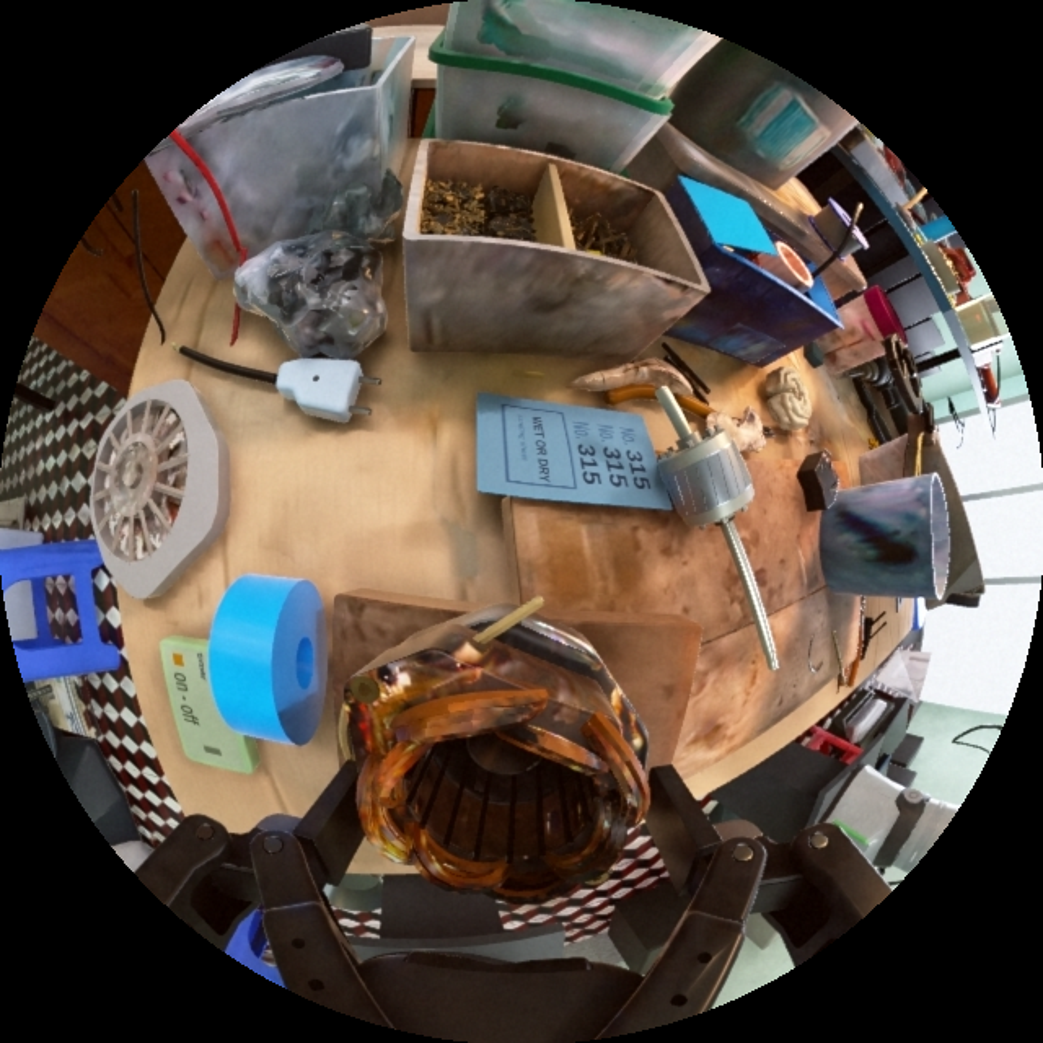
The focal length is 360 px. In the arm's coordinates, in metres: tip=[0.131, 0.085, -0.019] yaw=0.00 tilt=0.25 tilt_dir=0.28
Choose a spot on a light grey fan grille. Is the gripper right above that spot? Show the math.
Light grey fan grille: at (137, 504)
Spot straight below the gripper: (497, 744)
Offset right in the picture ~ -0.211 m
Offset up in the picture ~ 0.095 m
Picture right, in the arm's axes = (cos(yaw), sin(yaw)) = (cos(0.00), sin(0.00)) = (1.000, 0.000)
Picture up, in the arm's axes = (-sin(yaw), cos(yaw)) = (0.000, 1.000)
Move = offset right * picture right + offset up * picture up = -0.211 * (1.000, 0.000) + 0.095 * (0.000, 1.000) = (-0.211, 0.095) m
Target = tip + move = (0.131, 0.085) + (-0.211, 0.095) = (-0.080, 0.180) m
Distance to move = sqrt((-0.211)**2 + 0.095**2) = 0.231 m
Lined up (within 0.02 m)? 0.231 >= 0.02, so no
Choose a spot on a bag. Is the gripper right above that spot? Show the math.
Bag: at (323, 308)
Spot straight below the gripper: (497, 744)
Offset right in the picture ~ -0.087 m
Offset up in the picture ~ 0.192 m
Picture right, in the arm's axes = (cos(yaw), sin(yaw)) = (cos(0.00), sin(0.00)) = (1.000, 0.000)
Picture up, in the arm's axes = (-sin(yaw), cos(yaw)) = (0.000, 1.000)
Move = offset right * picture right + offset up * picture up = -0.087 * (1.000, 0.000) + 0.192 * (0.000, 1.000) = (-0.087, 0.192) m
Target = tip + move = (0.131, 0.085) + (-0.087, 0.192) = (0.044, 0.277) m
Distance to move = sqrt((-0.087)**2 + 0.192**2) = 0.211 m
Lined up (within 0.02 m)? 0.211 >= 0.02, so no
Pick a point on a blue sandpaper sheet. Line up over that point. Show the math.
Blue sandpaper sheet: at (532, 468)
Spot straight below the gripper: (497, 744)
Offset right in the picture ~ 0.024 m
Offset up in the picture ~ 0.116 m
Picture right, in the arm's axes = (cos(yaw), sin(yaw)) = (cos(0.00), sin(0.00)) = (1.000, 0.000)
Picture up, in the arm's axes = (-sin(yaw), cos(yaw)) = (0.000, 1.000)
Move = offset right * picture right + offset up * picture up = 0.024 * (1.000, 0.000) + 0.116 * (0.000, 1.000) = (0.024, 0.116) m
Target = tip + move = (0.131, 0.085) + (0.024, 0.116) = (0.155, 0.201) m
Distance to move = sqrt(0.024**2 + 0.116**2) = 0.118 m
Lined up to begin with (within 0.02 m)? 0.118 >= 0.02, so no
